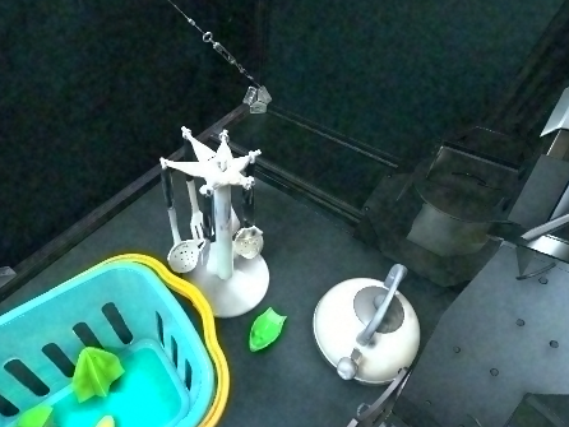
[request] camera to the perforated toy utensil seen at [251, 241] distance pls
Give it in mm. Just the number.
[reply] 399
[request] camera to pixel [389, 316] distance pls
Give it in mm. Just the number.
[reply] 390
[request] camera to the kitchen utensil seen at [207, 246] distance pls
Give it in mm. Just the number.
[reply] 373
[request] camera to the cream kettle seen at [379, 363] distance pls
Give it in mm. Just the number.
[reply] 387
